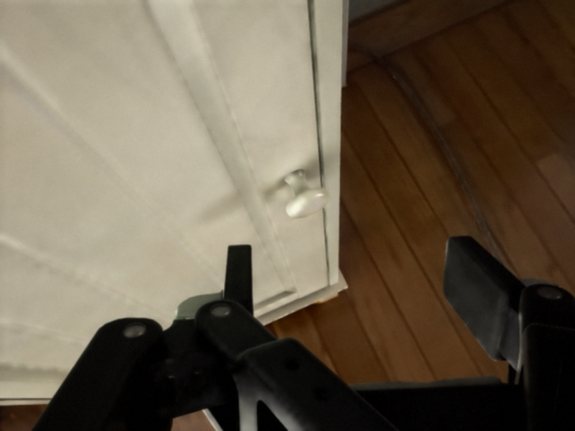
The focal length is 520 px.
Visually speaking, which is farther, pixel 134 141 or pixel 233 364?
pixel 134 141

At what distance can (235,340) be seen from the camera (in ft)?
0.347

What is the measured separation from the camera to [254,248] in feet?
1.431

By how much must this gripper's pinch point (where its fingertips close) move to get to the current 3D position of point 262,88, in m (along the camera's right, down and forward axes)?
(-0.030, -0.069, 0.051)

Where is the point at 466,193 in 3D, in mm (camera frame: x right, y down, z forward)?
(263, -32, 769)

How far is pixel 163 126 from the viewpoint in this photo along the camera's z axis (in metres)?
0.232

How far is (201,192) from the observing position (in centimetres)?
30.4

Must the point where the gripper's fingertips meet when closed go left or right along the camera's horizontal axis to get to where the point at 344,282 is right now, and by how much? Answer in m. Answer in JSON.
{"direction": "right", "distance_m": 0.054}

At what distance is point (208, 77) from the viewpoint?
8.07 inches

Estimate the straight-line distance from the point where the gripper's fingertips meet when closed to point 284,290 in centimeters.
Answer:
45.6

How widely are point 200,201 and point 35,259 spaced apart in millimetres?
97

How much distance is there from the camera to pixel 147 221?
0.308 metres

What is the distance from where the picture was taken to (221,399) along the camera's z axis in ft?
0.388

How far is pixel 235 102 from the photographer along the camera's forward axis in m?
0.224

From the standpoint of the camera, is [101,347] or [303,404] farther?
[101,347]

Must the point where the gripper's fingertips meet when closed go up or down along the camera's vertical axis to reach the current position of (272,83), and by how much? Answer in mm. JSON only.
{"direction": "up", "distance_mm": 71}

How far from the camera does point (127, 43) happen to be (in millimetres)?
180

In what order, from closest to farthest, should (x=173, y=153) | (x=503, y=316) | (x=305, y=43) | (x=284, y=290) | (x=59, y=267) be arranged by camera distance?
(x=503, y=316)
(x=305, y=43)
(x=173, y=153)
(x=59, y=267)
(x=284, y=290)

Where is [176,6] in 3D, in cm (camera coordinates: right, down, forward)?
(-3.6, -6.7, 16.8)

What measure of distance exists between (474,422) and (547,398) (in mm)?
12

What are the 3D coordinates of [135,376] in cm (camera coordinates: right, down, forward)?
(-3.0, 3.1, 10.1)

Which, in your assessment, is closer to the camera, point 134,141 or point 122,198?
point 134,141

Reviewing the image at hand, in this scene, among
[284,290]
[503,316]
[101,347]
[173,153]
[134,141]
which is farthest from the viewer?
[284,290]

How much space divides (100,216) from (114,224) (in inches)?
0.60

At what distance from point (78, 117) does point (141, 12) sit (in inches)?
2.15

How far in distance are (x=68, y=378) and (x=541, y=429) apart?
0.080 m

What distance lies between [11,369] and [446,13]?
32.58 inches
